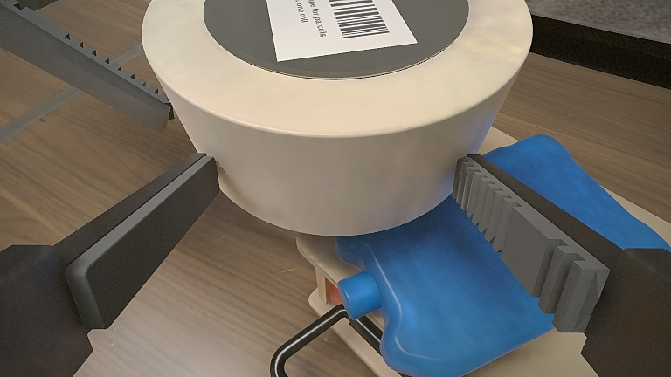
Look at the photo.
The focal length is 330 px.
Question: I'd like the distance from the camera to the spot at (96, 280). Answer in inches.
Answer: 1.9

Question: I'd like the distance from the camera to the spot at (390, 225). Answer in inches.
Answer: 4.3

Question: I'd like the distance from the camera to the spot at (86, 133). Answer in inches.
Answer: 14.5

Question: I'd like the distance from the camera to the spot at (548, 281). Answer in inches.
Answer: 2.1

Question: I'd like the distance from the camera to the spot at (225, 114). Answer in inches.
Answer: 2.9

